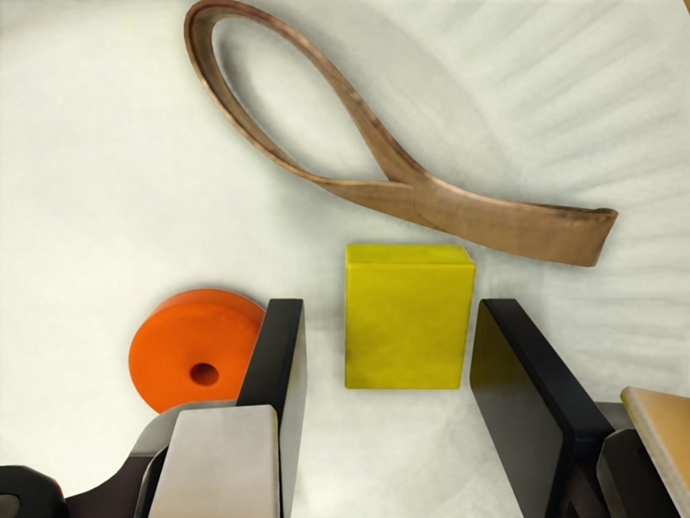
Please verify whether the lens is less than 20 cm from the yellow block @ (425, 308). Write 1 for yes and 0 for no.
1
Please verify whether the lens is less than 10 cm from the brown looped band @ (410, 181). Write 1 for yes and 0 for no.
1
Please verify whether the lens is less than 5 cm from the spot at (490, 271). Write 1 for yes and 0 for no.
0
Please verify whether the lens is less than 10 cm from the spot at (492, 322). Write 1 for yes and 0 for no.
1
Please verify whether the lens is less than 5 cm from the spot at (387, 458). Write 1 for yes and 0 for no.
0
